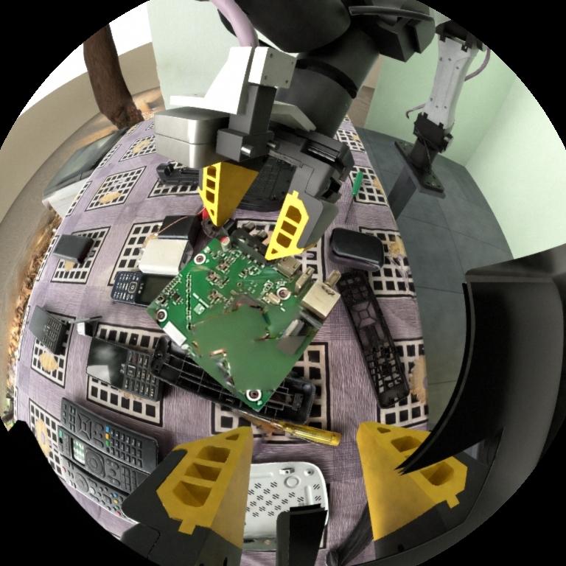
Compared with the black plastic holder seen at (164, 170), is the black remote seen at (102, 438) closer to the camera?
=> yep
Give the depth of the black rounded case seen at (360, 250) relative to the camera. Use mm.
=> 278
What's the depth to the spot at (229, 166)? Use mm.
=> 148
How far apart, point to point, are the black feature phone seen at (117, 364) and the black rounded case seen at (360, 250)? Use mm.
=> 356
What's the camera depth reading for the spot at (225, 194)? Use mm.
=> 167
